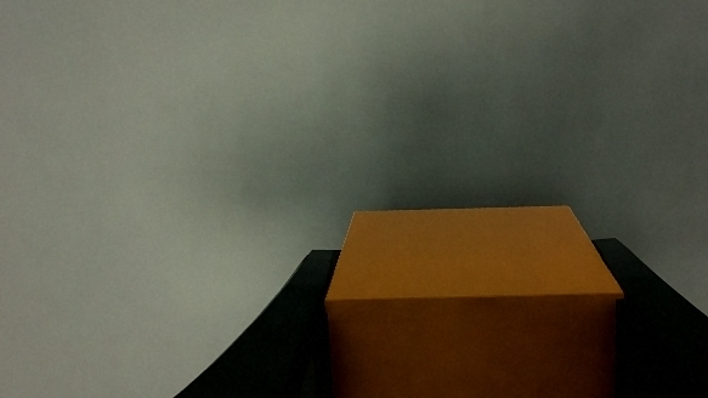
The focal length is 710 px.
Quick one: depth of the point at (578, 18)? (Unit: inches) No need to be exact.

Depth: 6 inches.

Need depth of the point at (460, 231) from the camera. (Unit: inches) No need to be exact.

That's 5 inches.

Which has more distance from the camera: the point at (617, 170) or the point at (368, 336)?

That's the point at (617, 170).

